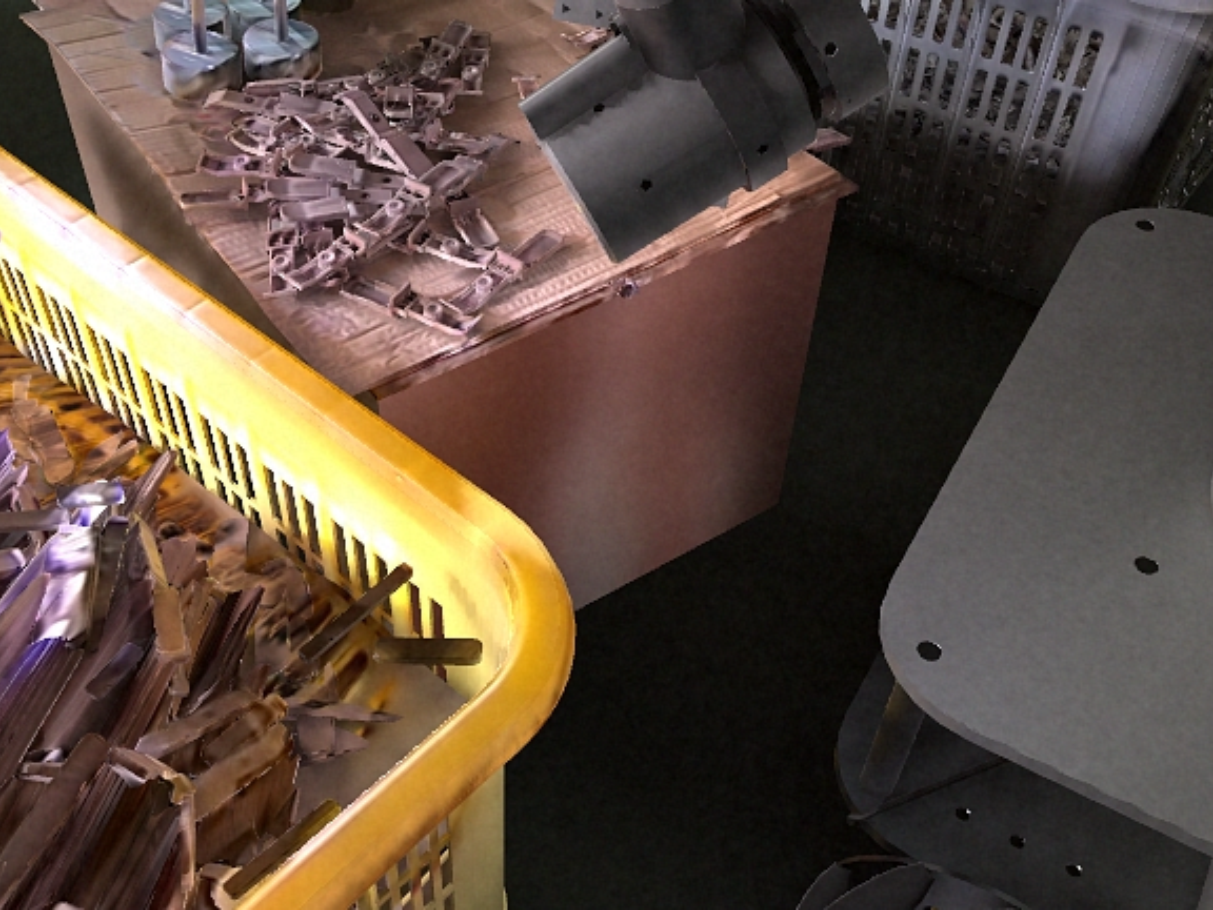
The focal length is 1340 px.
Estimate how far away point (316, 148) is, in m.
0.963
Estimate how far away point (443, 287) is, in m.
0.864
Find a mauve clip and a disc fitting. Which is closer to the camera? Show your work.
Mauve clip: pixel (413, 192), depth: about 89.8 cm
Disc fitting: pixel (184, 74), depth: about 100.4 cm
Comparison: 89.8 < 100.4
Closer to the camera: mauve clip
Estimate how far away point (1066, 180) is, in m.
1.214
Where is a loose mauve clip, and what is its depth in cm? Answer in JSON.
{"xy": [359, 287], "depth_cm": 86.4}
